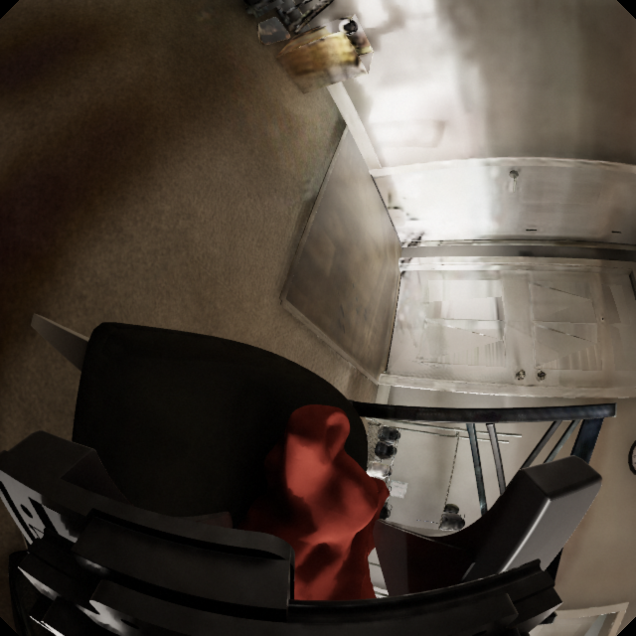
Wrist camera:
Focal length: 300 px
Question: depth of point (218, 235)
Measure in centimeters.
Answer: 76.2 cm

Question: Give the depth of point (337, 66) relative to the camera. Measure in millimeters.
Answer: 910 mm

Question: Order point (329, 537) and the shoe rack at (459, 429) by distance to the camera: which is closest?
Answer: Point (329, 537)

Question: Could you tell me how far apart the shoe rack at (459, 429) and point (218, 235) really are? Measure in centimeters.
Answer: 128.9 cm

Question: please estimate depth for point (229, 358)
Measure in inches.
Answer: 7.8 in

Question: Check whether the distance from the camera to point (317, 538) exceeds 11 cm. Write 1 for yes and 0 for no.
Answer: 1

